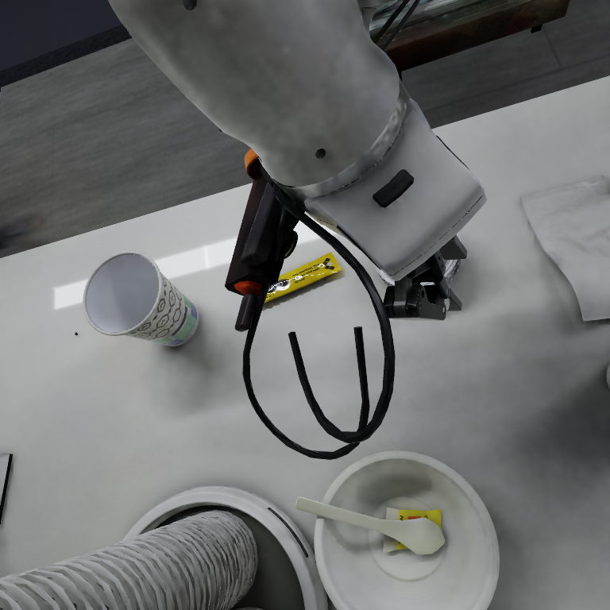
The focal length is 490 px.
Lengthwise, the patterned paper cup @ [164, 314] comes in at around 12 centimetres.
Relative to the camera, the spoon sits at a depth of 45 centimetres.
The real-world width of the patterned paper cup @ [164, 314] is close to 8 centimetres.
